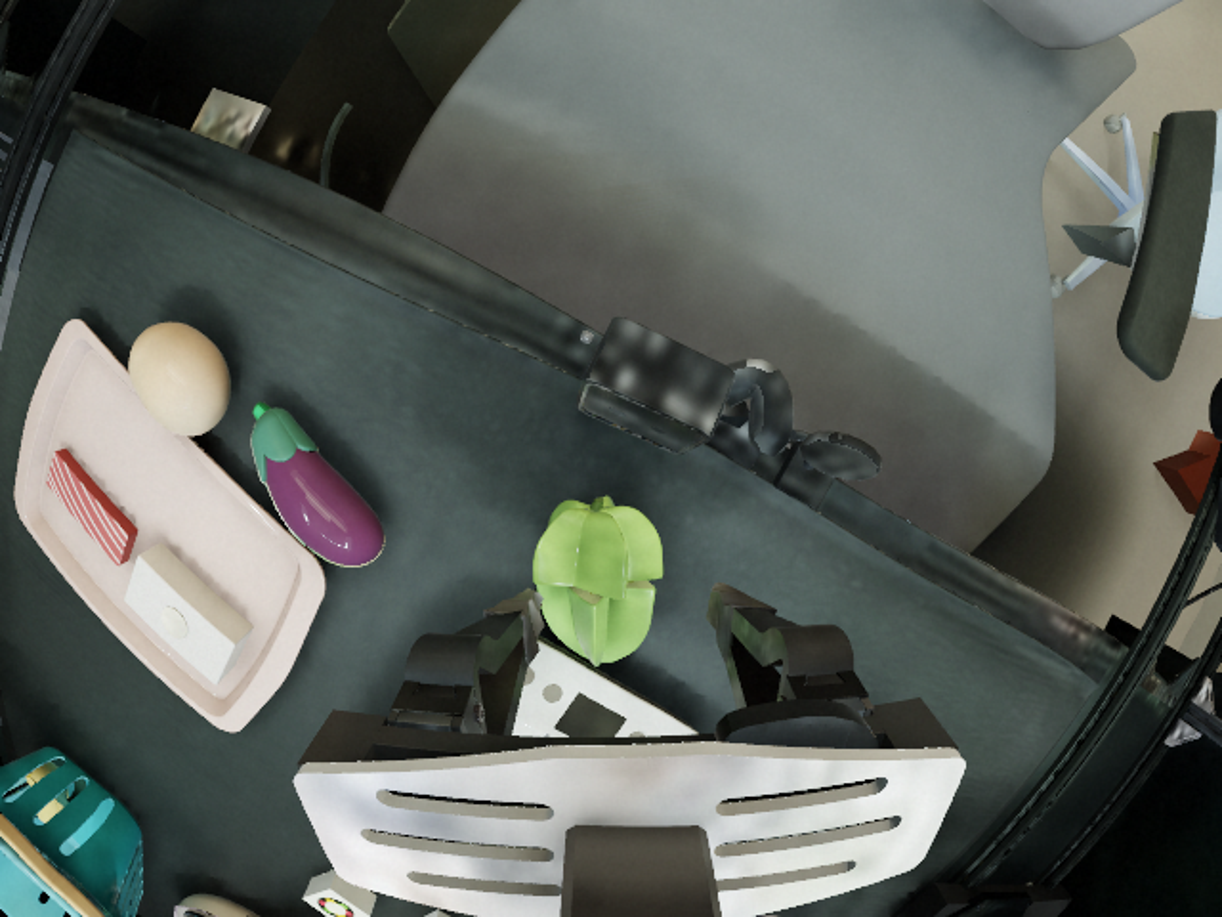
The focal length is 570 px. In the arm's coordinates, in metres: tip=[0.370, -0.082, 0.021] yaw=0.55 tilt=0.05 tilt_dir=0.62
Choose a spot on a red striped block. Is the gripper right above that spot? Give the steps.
Red striped block: pixel (107, 516)
Where the gripper would land: (624, 599)
Gap right in the picture ~ -0.279 m
Gap up in the picture ~ 0.022 m
Picture right, in the arm's axes = (cos(yaw), sin(yaw)) = (cos(0.55), sin(0.55)) = (0.853, 0.523)
Picture up, in the arm's axes = (-sin(yaw), cos(yaw)) = (-0.523, 0.853)
Move = gap right * picture right + gap up * picture up = -0.279 * (0.853, 0.523) + 0.022 * (-0.523, 0.853) = (-0.249, -0.127) m
Target = tip + move = (0.370, -0.082) + (-0.249, -0.127) = (0.121, -0.209) m
Distance to move = sqrt((-0.249)**2 + (-0.127)**2) = 0.280 m
Lined up (within 0.02 m)? 0.280 >= 0.02, so no
